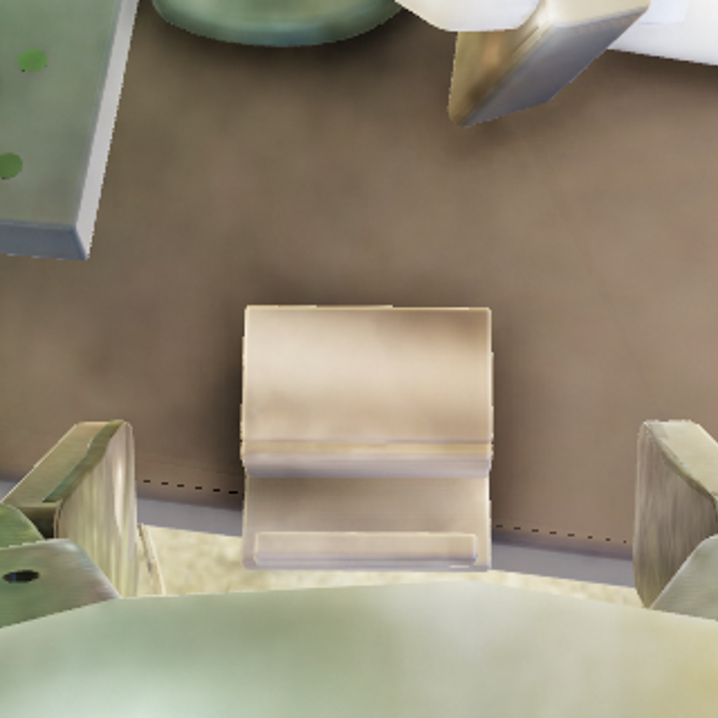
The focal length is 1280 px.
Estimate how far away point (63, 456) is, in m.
0.137
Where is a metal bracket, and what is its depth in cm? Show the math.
Location: (409, 472)
Edge pixels: (365, 571), (368, 307)
Span in the image = √((368 - 365)² + (571 - 307)²) = 264 px
Actual span ≈ 4.5 cm
Depth = focal length · actual span / span in the image = 1280 · 4.5 / 264 = 21.8 cm
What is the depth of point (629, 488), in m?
0.231
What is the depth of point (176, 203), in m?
0.258
